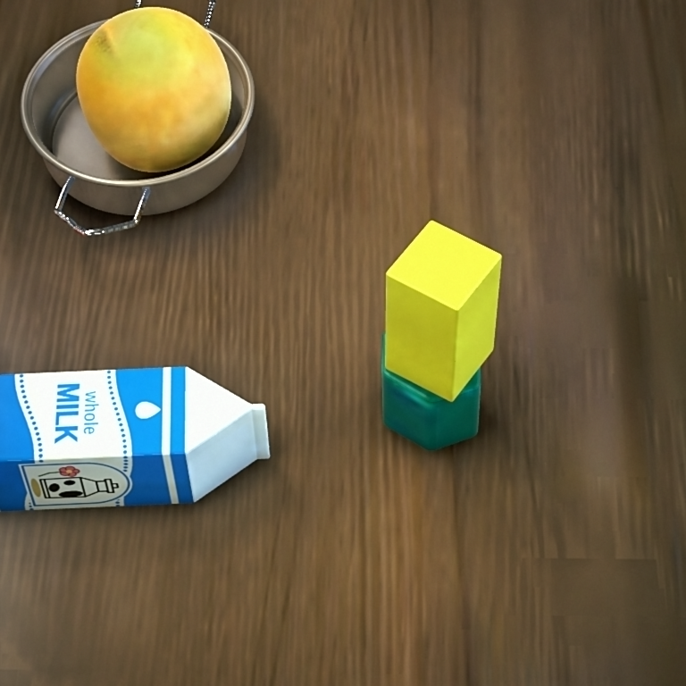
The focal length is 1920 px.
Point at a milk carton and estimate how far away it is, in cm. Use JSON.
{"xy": [126, 410], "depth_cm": 72.4}
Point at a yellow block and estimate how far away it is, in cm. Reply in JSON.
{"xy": [459, 336], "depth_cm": 68.9}
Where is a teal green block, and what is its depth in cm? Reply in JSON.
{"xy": [415, 403], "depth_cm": 73.1}
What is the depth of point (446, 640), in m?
0.712
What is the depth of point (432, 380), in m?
0.717
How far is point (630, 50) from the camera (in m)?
0.873
